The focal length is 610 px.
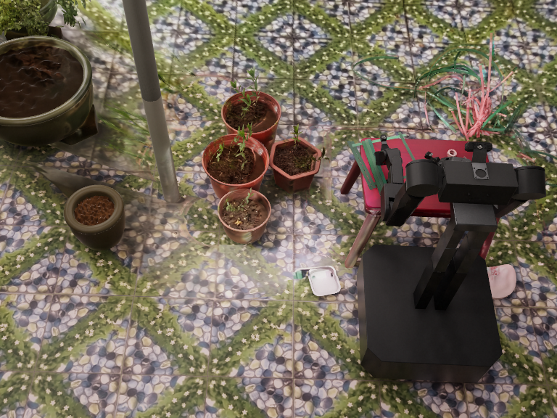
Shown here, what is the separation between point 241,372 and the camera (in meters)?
2.894

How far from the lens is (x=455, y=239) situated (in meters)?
2.359

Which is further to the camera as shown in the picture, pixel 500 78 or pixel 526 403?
pixel 500 78

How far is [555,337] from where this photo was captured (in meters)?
3.053

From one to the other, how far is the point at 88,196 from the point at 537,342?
2378 mm

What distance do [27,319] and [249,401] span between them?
1.164 metres

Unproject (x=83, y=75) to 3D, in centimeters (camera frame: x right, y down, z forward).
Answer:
(-110.4, -75.5, 347.8)

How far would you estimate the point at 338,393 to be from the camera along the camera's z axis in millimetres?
2853

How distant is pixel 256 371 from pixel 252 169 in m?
1.083

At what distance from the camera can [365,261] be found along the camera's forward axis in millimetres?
2982

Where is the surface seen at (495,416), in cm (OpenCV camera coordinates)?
(99.8, 95.5, 281.8)

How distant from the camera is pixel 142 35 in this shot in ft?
8.106

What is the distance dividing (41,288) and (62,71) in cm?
127.2

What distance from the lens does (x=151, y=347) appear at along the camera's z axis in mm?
2949

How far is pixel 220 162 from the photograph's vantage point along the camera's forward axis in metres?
3.368

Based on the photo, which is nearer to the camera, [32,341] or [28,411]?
[28,411]

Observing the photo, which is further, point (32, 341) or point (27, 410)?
point (32, 341)
